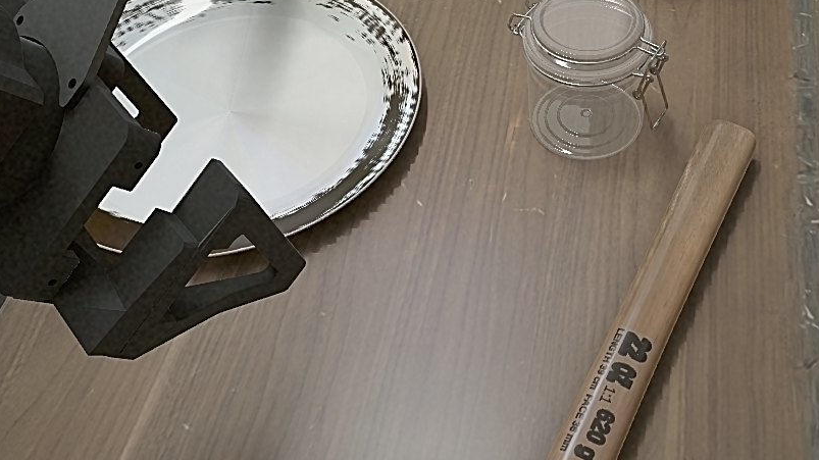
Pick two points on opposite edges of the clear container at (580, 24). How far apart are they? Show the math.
Real size ≈ 8.9 cm
Edge pixels: (528, 84), (664, 52)
Apparent size = √((664 − 528)² + (84 − 52)²) = 140 px
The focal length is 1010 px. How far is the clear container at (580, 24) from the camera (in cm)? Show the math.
Depth = focal length × real size / apparent size = 1010 × 8.9 / 140 = 64.2 cm
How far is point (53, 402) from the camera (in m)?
0.549
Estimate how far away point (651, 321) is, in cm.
54.6
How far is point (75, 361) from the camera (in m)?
0.565
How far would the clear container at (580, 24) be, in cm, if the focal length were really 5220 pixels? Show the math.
Depth = focal length × real size / apparent size = 5220 × 8.9 / 140 = 331.8 cm
